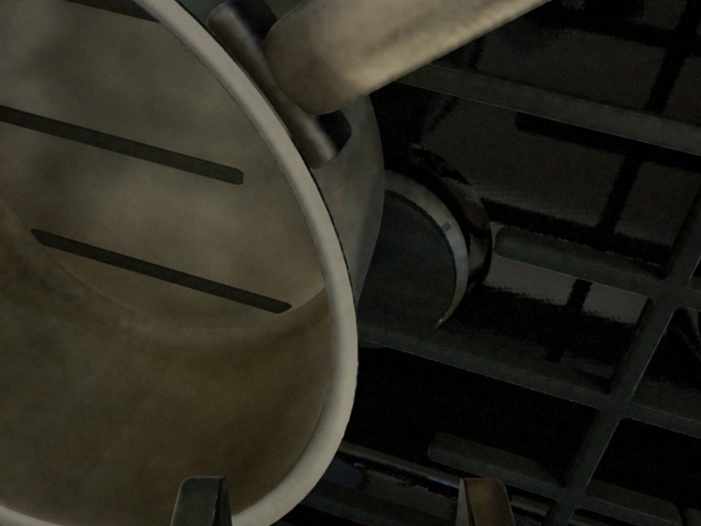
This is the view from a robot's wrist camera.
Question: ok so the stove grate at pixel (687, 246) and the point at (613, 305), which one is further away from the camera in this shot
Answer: point at (613, 305)

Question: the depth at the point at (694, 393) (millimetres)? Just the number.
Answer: 334

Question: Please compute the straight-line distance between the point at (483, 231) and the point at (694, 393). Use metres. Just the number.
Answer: 0.123

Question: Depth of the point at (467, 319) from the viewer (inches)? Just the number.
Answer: 13.6

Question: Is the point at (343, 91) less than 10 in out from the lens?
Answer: yes

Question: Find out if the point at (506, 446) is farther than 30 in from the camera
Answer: no

